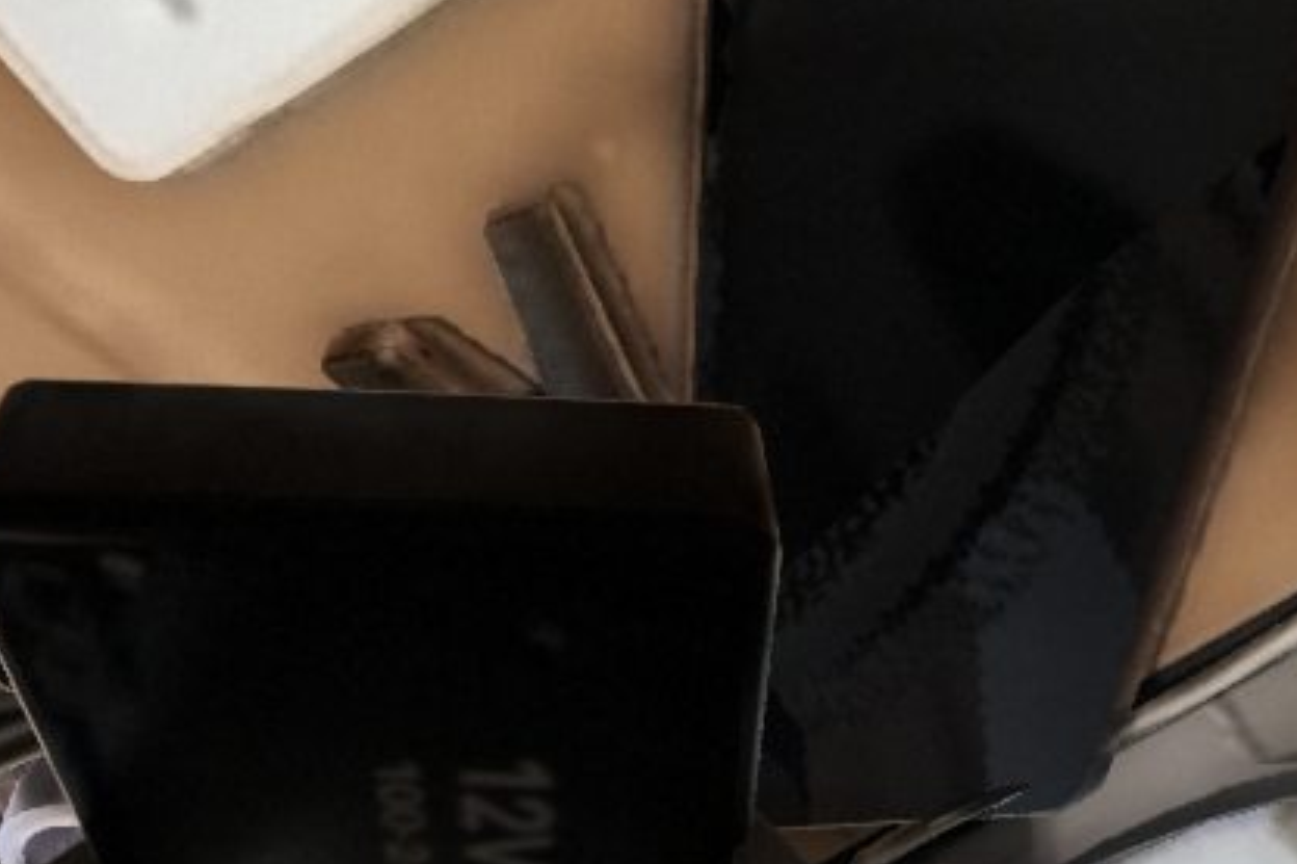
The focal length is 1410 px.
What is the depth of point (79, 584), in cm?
10.1
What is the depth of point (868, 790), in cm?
25.3
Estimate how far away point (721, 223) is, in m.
0.182
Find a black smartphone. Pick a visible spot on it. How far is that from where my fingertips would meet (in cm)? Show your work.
Where the fingertips would meet: pixel (430, 858), depth ≈ 14.0 cm
Black smartphone: pixel (1014, 450), depth ≈ 20.4 cm
Ahead = object depth − fingertip depth = 20.4 − 14.0 = 6.4 cm
Right of the fingertips ≈ 7.9 cm
Down from the fingertips ≈ -4.8 cm
Distance = √(ahead² + right² + down²) = √(6.4² + 7.9² + (-4.8)²) = 11.2 cm
